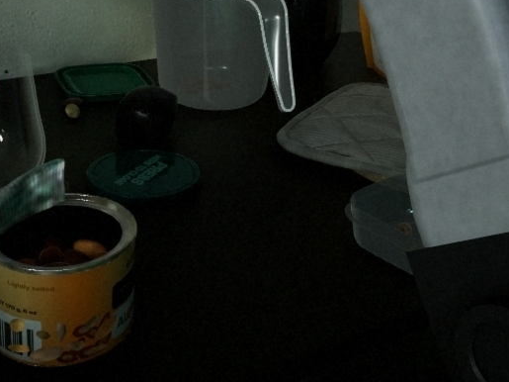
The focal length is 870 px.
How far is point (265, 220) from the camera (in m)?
0.639
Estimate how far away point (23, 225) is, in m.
0.516
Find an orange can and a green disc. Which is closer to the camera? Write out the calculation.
Orange can: pixel (62, 298), depth ≈ 45.3 cm
Green disc: pixel (132, 173), depth ≈ 67.9 cm
Comparison: 45.3 < 67.9
Closer: orange can
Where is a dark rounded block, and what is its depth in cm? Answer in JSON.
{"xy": [136, 117], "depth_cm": 71.6}
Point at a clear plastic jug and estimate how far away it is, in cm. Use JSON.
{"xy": [240, 42], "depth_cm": 79.2}
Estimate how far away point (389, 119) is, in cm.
79.1
